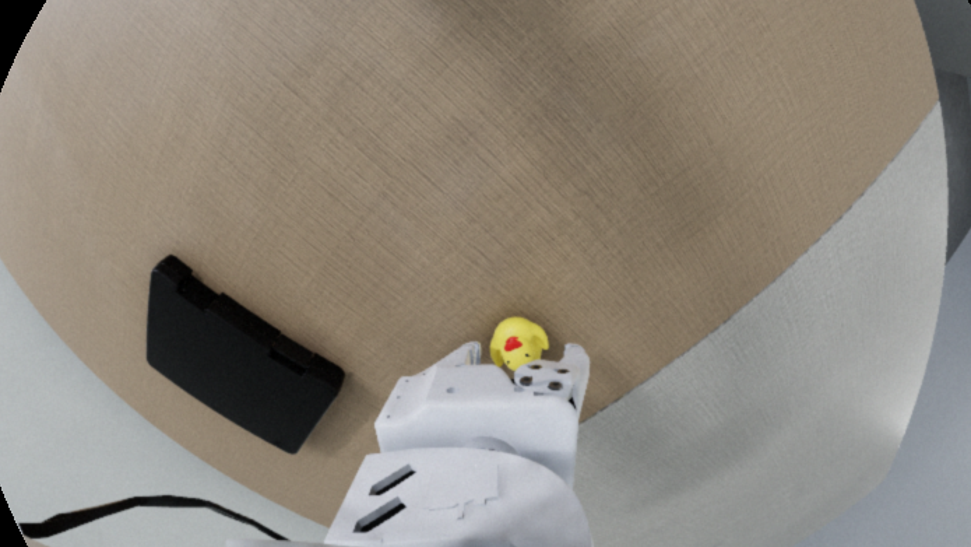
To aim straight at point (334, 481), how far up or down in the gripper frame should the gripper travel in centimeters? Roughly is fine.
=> Down by 18 cm.
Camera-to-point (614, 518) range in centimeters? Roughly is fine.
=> 38 cm.
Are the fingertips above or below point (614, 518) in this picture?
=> Above.
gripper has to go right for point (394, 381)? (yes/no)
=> No.
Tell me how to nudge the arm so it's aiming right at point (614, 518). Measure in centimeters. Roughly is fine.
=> Right by 13 cm, down by 28 cm.
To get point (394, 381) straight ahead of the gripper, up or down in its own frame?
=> Down.
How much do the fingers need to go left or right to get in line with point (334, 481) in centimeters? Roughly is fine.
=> Left by 17 cm.
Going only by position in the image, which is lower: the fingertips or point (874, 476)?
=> Point (874, 476).
